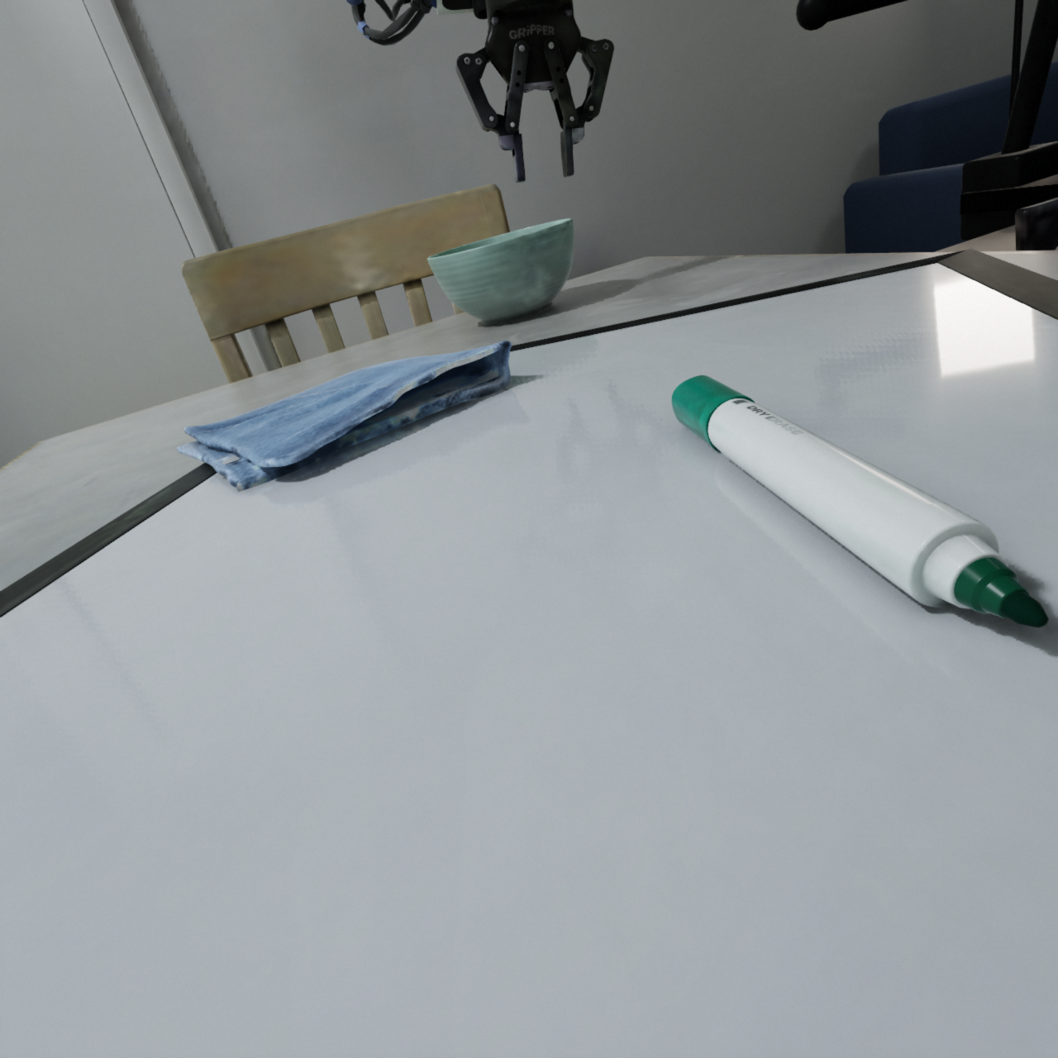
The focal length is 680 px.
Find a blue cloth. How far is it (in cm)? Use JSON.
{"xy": [285, 424], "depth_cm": 35.9}
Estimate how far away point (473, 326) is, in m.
0.71
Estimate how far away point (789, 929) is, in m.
0.09
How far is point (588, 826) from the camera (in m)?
0.11
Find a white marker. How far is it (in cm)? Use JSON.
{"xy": [844, 484], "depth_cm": 15.0}
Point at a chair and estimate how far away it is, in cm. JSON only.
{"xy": [391, 253], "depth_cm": 91.5}
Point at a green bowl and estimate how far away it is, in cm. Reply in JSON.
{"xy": [507, 276], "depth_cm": 62.5}
